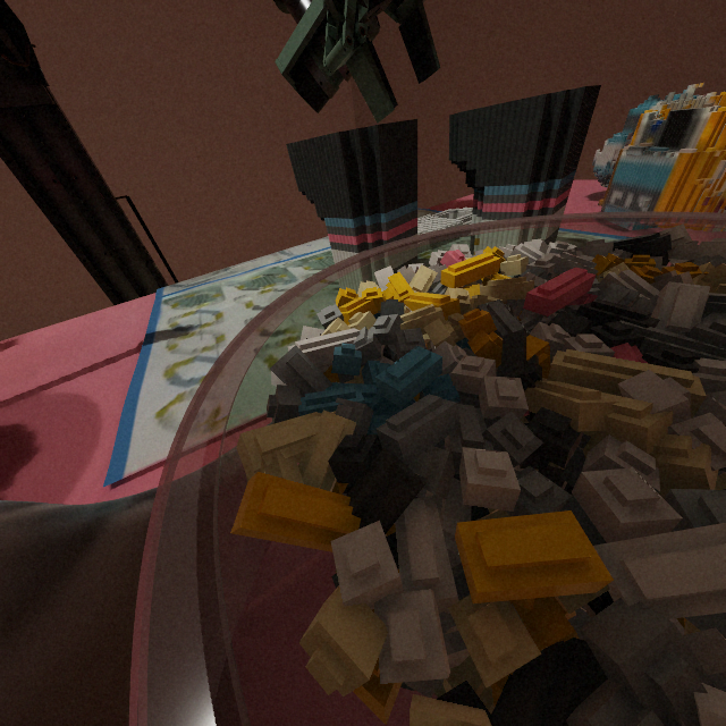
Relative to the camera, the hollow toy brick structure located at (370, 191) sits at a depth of 6.3 inches.
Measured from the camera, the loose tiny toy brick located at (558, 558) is 1.1 inches away.
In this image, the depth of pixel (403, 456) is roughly 1.7 inches.
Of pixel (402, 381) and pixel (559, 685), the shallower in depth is pixel (559, 685).
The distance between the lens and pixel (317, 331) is 3.1 inches.
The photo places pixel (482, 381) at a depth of 2.1 inches.
